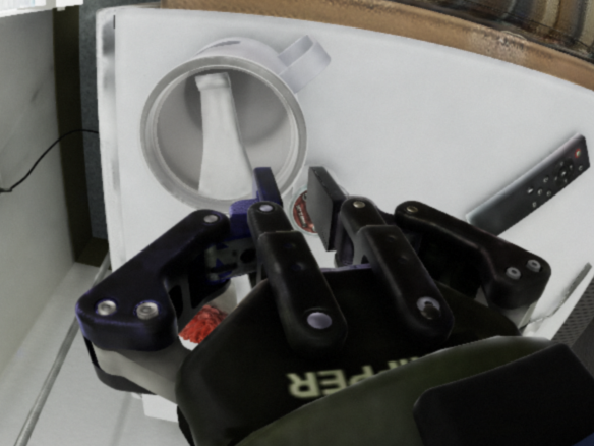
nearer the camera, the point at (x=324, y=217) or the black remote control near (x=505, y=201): the point at (x=324, y=217)
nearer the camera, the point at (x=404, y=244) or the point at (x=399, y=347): the point at (x=399, y=347)
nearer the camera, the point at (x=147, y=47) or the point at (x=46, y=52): the point at (x=147, y=47)
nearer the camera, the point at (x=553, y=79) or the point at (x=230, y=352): the point at (x=230, y=352)
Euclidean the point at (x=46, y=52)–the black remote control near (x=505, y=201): 911 mm
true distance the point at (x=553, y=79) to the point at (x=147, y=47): 358 mm
